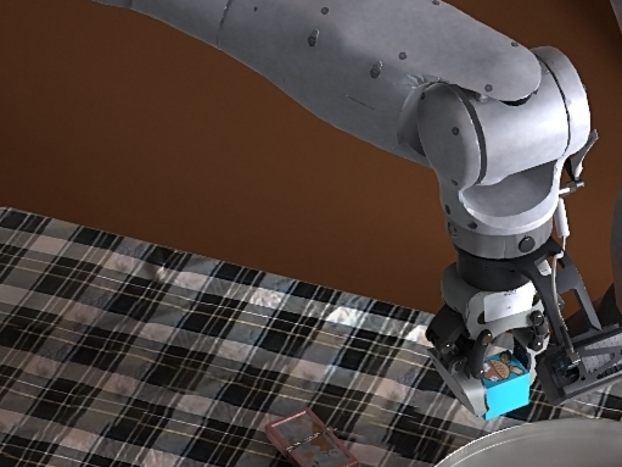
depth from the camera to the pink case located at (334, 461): 2.16 m
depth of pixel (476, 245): 1.97 m
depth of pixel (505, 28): 3.98 m
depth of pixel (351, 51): 1.90 m
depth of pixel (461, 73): 1.89 m
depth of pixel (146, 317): 2.32 m
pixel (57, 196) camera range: 3.70 m
